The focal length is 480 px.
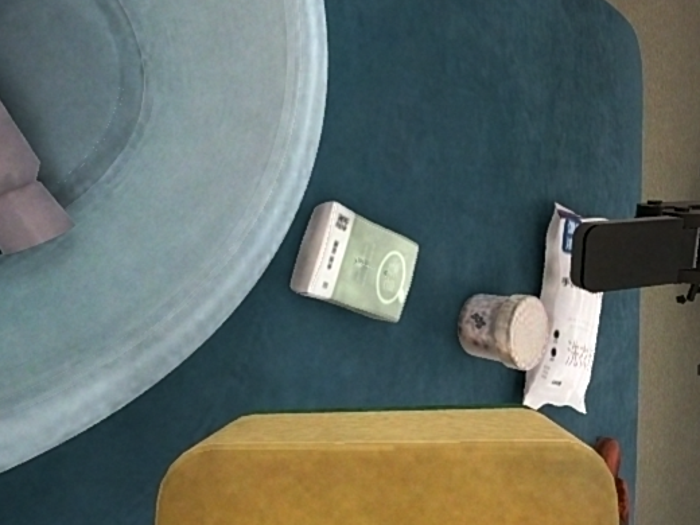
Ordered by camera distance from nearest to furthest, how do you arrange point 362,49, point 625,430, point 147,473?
point 147,473 → point 362,49 → point 625,430

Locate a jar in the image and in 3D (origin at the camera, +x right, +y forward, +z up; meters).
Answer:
(474,310), at (0.095, 0.365, -0.036)

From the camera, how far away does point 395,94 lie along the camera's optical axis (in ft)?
1.06

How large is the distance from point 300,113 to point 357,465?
130 millimetres

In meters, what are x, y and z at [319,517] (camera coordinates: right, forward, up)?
(-0.004, 0.073, -0.037)

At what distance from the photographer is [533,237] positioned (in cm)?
44.1

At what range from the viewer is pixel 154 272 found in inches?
6.52

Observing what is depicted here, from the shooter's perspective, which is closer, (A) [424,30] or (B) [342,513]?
(B) [342,513]

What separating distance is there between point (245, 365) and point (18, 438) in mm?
141

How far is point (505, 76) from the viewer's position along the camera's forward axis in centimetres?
40.4

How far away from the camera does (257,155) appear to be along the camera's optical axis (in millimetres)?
174

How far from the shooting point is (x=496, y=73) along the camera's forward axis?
1.297 ft

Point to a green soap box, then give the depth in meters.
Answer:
[376,255], 0.285 meters

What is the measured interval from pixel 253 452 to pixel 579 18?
0.56 meters

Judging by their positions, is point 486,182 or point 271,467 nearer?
point 271,467

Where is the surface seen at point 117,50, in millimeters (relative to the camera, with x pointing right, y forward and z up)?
(-101, 213, 93)

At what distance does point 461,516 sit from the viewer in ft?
0.24

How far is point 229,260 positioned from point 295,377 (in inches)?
5.61

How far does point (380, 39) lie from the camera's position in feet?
1.03
